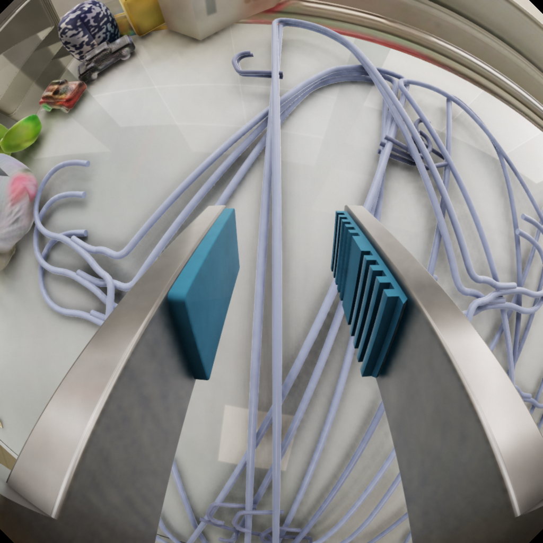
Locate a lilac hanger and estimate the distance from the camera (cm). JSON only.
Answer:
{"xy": [276, 183], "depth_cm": 13.0}

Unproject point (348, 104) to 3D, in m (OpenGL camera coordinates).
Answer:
(0.056, 0.122, -0.155)

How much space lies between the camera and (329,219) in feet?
0.490

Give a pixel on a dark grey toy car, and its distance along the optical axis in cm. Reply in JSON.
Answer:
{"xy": [105, 51], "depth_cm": 14.0}

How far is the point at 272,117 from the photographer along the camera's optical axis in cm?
13.4

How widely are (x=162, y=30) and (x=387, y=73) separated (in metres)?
0.222

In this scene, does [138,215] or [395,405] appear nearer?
[395,405]

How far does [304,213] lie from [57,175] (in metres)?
0.206

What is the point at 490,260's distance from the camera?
131 mm

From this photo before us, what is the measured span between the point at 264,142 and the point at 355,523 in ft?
0.994

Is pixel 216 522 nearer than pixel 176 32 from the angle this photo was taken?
Yes

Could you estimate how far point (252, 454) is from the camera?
12.5cm

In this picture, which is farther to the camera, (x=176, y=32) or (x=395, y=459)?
(x=176, y=32)

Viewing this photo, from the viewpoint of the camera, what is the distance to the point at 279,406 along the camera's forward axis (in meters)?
0.123

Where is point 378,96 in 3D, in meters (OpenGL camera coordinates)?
(0.083, 0.135, -0.155)

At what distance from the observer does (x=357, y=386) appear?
0.469 feet

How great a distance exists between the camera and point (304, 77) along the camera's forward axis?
15.7 cm

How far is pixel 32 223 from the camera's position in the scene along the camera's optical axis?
14.9cm

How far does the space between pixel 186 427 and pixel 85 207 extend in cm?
17.1
